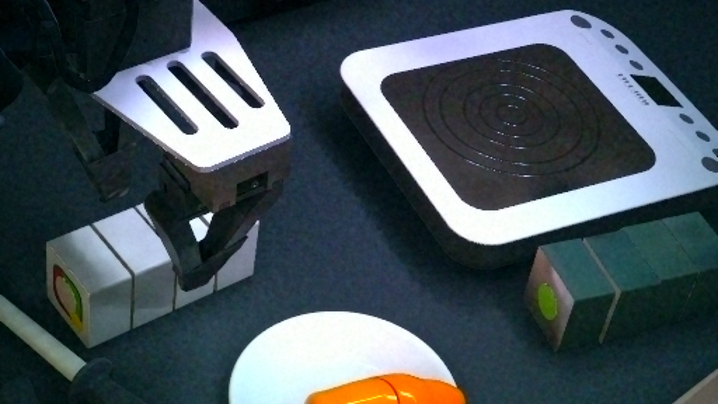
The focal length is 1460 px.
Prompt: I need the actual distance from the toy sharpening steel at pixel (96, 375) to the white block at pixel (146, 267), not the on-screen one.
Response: It's about 5.3 cm.

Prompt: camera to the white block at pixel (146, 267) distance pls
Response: Maybe 63.3 cm.

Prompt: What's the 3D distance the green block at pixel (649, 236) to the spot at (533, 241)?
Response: That's roughly 5.5 cm.

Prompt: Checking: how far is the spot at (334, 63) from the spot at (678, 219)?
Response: Best guess: 21.9 cm.

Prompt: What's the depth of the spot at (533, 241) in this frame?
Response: Estimated at 69.3 cm.

